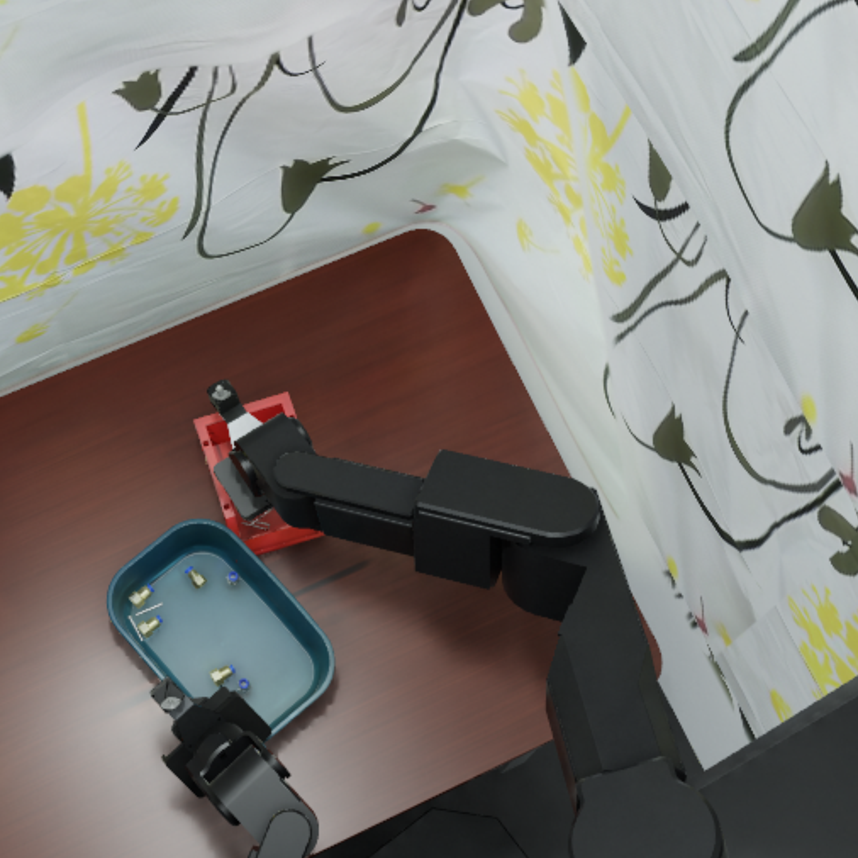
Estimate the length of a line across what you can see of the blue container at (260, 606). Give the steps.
Actual size ≈ 24.5 cm
Edges: (147, 547), (296, 717)
Size in pixels = √((296 - 147)² + (717 - 547)²) = 226 px
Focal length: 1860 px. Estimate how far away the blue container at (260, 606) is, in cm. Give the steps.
Distance = focal length · actual size / size in pixels = 1860 · 24.5 / 226 = 201.6 cm
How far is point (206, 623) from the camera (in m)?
2.046
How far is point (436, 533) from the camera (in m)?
1.742
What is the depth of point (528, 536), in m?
1.699
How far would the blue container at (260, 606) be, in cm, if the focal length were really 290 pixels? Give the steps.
Distance = focal length · actual size / size in pixels = 290 · 24.5 / 226 = 31.4 cm
